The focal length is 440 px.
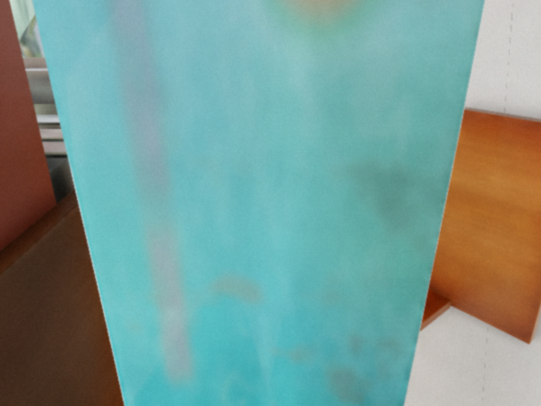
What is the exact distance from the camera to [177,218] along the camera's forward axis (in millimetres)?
30

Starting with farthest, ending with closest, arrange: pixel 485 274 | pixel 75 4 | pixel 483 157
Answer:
pixel 485 274, pixel 483 157, pixel 75 4

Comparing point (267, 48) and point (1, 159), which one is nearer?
point (267, 48)

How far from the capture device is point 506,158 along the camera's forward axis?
0.312 m

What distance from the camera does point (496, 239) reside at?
336mm

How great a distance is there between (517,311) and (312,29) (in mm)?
379

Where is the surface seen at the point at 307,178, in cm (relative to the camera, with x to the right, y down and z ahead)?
(0.2, -0.2, 2.9)

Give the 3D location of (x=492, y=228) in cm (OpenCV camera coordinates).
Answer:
(16.8, 1.9, 33.6)

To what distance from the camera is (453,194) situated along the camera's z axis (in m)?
0.352

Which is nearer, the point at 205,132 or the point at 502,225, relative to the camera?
the point at 205,132

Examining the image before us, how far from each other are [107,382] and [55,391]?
0.047 meters

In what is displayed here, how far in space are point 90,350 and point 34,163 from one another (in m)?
0.083

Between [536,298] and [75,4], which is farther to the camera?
[536,298]

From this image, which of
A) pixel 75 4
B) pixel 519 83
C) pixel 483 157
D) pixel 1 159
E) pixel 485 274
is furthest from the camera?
pixel 485 274

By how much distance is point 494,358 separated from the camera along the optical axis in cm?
38.1

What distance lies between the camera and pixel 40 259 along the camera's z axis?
0.152m

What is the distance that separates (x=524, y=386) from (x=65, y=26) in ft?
1.440

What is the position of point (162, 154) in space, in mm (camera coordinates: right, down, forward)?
(-7, -3, 28)

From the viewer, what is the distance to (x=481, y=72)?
0.316m

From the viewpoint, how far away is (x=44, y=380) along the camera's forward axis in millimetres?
155

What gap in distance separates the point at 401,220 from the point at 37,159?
167 mm

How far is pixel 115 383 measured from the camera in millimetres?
216

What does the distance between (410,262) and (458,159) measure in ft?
1.113
